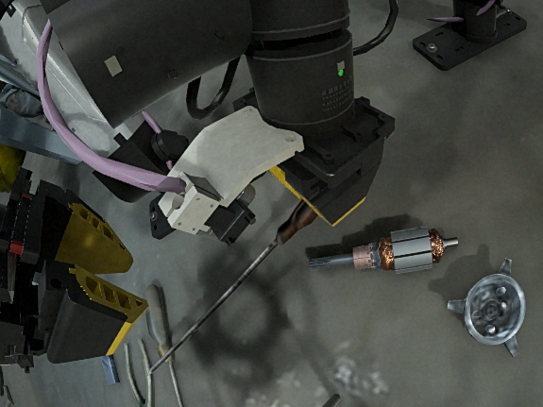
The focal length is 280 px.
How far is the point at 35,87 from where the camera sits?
0.190 m

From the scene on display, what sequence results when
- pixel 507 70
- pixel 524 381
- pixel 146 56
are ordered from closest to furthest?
1. pixel 146 56
2. pixel 524 381
3. pixel 507 70

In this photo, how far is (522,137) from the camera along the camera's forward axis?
0.215 meters

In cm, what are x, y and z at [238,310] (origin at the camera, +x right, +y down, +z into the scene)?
(-3.6, 11.9, 29.8)

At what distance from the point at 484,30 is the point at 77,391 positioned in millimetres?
885

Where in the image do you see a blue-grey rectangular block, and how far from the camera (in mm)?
(113,381), 324 mm

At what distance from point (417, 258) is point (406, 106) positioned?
18.7 cm

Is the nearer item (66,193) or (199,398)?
(66,193)

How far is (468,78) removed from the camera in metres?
0.266

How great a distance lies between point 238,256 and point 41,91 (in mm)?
264

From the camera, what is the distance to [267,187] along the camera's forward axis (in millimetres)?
342

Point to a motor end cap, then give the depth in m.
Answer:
[500, 319], 0.170 m

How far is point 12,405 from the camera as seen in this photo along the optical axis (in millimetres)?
505

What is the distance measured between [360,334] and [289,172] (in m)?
0.173

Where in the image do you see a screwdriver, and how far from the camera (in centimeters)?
(304, 216), 22.5 centimeters

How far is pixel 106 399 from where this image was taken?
0.333 meters

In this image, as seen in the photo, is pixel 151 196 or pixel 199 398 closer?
pixel 199 398

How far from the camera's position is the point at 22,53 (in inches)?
6.47

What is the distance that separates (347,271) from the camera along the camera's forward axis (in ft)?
0.858

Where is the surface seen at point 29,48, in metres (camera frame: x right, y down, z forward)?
(-0.222, -0.145, 0.164)
